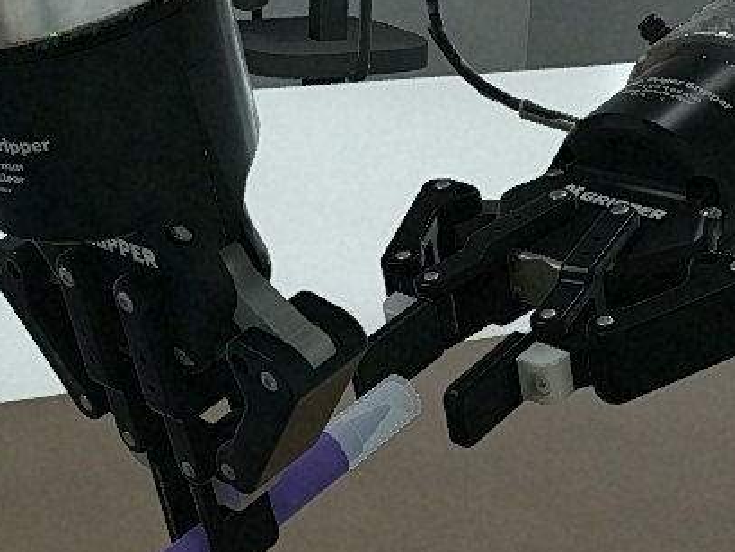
How far back from the lens is the surface at (390, 186)?
a) 229.7 cm b) 144.1 cm c) 366.1 cm

b) 144.1 cm

How far back from the lens is the surface at (462, 308)?
a) 91.7 cm b) 246.9 cm c) 150.5 cm d) 55.9 cm

d) 55.9 cm

How far back from the lens is the surface at (13, 160)?
a) 7.1 cm b) 12.2 cm c) 36.2 cm d) 21.0 cm

c) 36.2 cm

How far back from the lens is the surface at (507, 283)?
a) 7.5 cm b) 14.6 cm c) 55.4 cm d) 28.4 cm

c) 55.4 cm

How far back from the lens is the surface at (42, 284)?
a) 22.8 cm b) 44.6 cm

b) 44.6 cm

